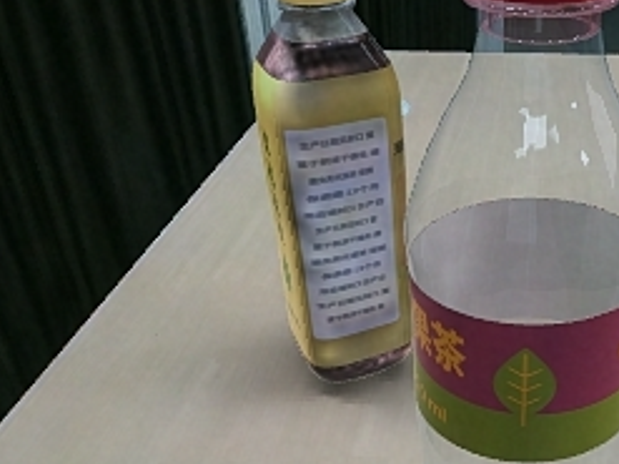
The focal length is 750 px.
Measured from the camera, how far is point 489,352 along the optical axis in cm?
16.5

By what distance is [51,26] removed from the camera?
2.589ft

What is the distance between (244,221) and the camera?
1.810 feet

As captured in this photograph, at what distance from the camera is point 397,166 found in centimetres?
33.3

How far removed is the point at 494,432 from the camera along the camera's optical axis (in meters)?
0.176

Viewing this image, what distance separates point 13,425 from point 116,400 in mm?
46

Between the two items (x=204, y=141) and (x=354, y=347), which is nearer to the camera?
(x=354, y=347)

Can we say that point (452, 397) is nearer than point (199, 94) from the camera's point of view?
Yes

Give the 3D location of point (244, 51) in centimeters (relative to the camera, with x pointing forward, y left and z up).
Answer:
(93.0, 6.8, 21.1)

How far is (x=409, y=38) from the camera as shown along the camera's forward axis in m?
1.142

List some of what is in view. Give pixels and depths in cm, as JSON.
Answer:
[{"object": "tea bottle", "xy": [347, 312], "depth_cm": 35.8}, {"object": "clear bottle", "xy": [499, 410], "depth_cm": 17.2}]

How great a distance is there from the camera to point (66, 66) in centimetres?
80.9

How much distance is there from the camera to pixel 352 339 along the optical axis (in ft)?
1.203

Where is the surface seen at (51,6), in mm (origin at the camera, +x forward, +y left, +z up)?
(782, 231, 209)

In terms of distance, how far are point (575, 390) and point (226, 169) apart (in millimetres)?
492

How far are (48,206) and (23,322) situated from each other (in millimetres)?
131

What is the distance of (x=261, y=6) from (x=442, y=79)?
0.251 meters
